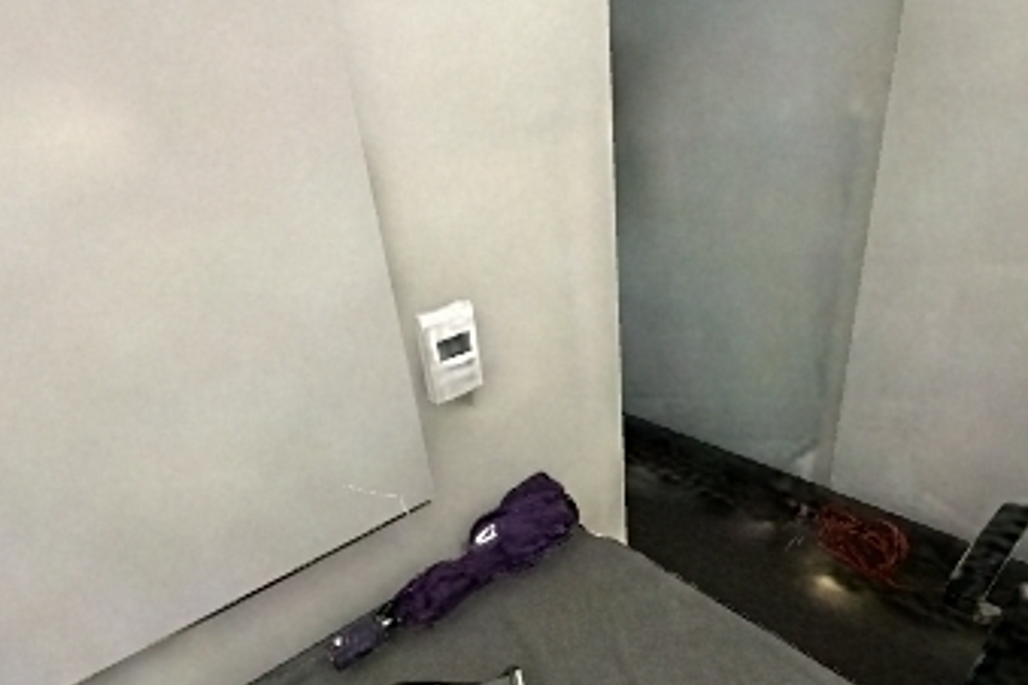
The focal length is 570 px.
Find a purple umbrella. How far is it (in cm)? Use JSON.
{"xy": [523, 534], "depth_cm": 82.4}
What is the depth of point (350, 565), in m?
0.772
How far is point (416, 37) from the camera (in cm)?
62.3
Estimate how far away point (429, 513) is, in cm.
82.7
